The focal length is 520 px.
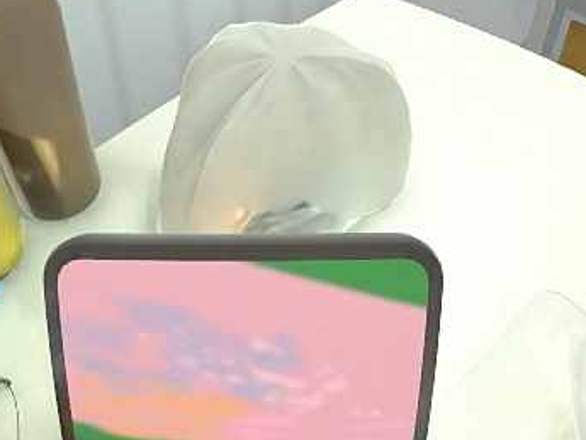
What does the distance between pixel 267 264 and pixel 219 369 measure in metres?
0.023

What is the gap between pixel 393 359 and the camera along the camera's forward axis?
0.100 m

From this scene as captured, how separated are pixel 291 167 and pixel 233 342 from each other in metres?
0.150

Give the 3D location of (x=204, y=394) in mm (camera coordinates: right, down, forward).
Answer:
(-17, 35, 98)

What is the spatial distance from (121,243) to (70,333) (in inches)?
0.86

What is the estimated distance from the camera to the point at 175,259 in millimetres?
94

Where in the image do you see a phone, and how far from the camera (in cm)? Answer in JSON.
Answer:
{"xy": [167, 361], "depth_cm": 9.7}

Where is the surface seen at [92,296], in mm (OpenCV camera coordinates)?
(-38, 15, 94)

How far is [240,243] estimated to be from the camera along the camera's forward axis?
0.095 metres

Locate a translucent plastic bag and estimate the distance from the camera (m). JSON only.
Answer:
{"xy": [301, 97], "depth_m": 0.227}

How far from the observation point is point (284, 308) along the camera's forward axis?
97 millimetres

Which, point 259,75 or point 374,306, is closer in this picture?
point 374,306

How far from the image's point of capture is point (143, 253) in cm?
9.4

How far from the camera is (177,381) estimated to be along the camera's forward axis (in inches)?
3.83

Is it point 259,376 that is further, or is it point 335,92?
point 335,92

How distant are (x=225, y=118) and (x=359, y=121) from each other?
0.244ft

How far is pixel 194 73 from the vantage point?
0.219 m

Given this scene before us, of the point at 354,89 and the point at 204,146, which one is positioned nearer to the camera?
the point at 204,146

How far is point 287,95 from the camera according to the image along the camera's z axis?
223 mm

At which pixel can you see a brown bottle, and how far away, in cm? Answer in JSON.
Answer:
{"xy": [14, 41], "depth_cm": 20.8}
